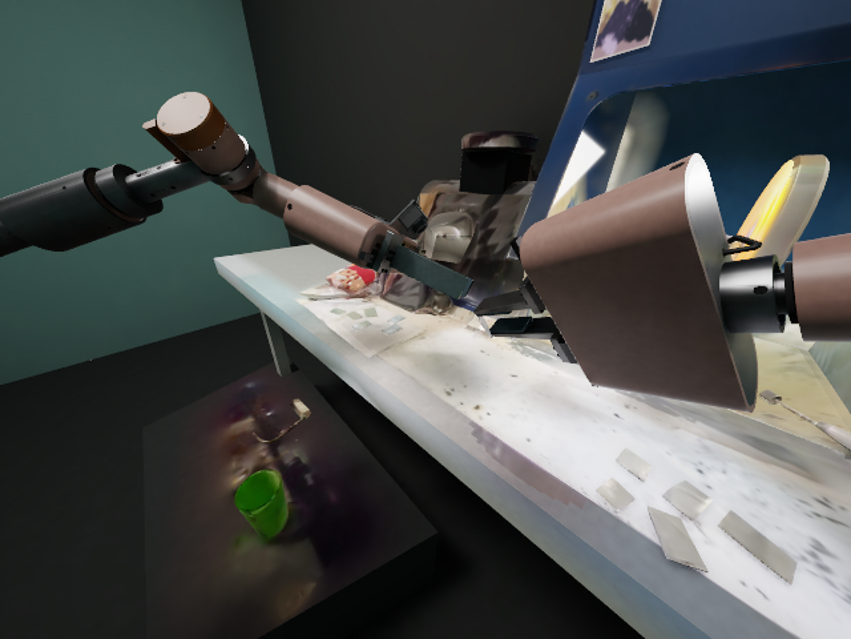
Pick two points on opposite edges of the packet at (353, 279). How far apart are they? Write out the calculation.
True size ≈ 8.9 cm
Endpoints: (332, 272), (372, 285)
Apparent size = √((372 - 332)² + (285 - 272)²) = 42 px
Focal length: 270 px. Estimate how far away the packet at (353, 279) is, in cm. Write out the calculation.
Depth = focal length · true size / apparent size = 270 · 8.9 / 42 = 57.2 cm
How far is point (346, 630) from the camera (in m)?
0.625
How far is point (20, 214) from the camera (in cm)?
26.2
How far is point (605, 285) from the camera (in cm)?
14.7
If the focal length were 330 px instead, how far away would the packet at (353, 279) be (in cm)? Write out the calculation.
Depth = focal length · true size / apparent size = 330 · 8.9 / 42 = 69.9 cm
